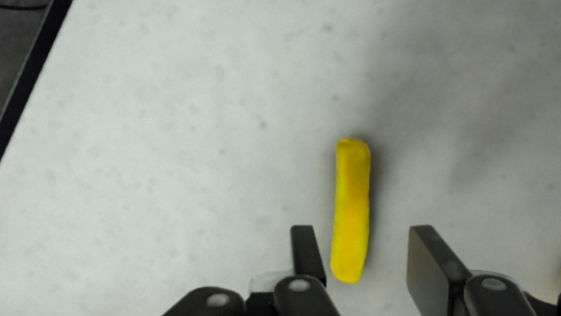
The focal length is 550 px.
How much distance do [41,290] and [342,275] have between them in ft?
0.39

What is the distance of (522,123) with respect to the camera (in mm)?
205

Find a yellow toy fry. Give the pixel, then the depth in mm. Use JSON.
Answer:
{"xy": [346, 212], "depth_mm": 205}

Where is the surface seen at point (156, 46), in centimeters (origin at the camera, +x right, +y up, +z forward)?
(-4.4, 4.0, 19.3)

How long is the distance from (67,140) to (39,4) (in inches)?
37.05

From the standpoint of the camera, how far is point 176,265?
215 mm

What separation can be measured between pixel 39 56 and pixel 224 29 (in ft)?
0.37

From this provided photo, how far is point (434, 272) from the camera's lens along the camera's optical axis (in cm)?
14.6

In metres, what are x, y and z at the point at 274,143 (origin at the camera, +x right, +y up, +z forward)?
(-0.002, 0.005, 0.204)

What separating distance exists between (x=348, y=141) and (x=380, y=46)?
35 millimetres

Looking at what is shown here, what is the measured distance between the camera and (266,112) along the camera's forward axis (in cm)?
20.1

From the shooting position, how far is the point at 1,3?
101.4cm

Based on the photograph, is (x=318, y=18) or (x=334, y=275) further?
(x=334, y=275)

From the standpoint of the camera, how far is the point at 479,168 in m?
0.21

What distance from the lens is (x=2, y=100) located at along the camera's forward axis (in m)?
1.06

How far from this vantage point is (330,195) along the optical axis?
20.9cm

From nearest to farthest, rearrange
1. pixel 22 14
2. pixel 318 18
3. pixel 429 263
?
pixel 429 263 < pixel 318 18 < pixel 22 14

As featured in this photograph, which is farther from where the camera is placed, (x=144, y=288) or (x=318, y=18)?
(x=144, y=288)
